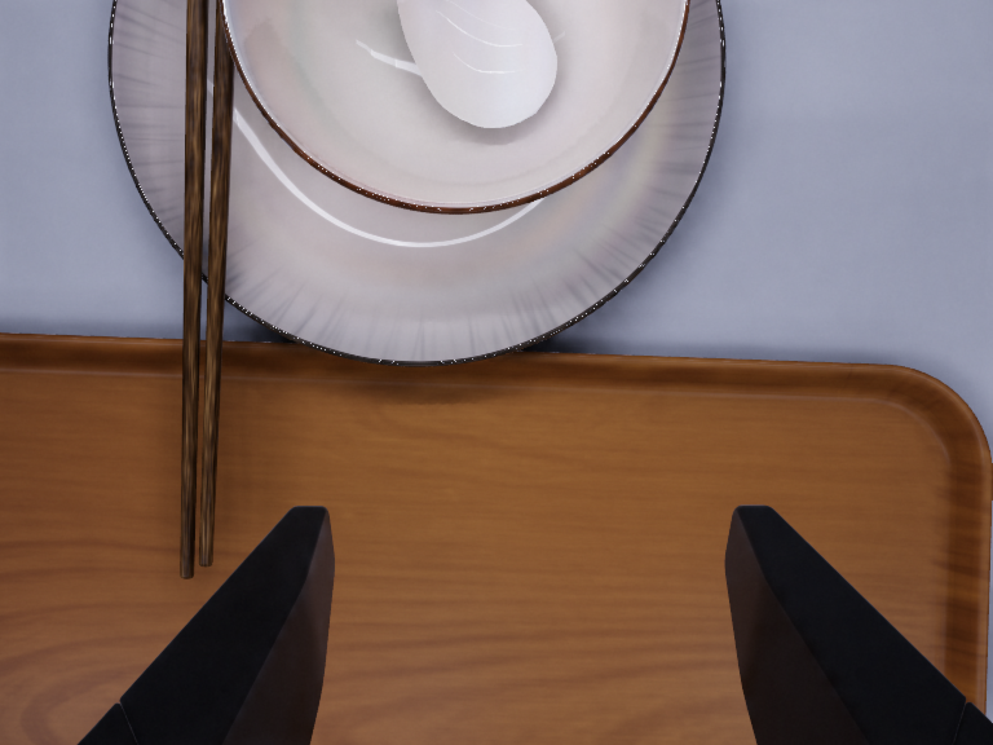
What distance is the brown wooden chopstick at pixel [192, 347] from the robot's fingertips? [m] A rough figure will do. Format: JSON
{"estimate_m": 0.19}
Looking down the gripper's axis, how far ahead of the tips is point [799, 292]? [m] A rough figure will do. Format: JSON
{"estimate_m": 0.19}
Tell me the sideways distance I'd have to cover to line up with point [144, 233]. [m] A rough figure will do. Format: JSON Use signs: + is right.
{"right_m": -0.12}
State whether point [799, 292] appears left or right of the gripper. Format: JSON
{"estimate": "right"}
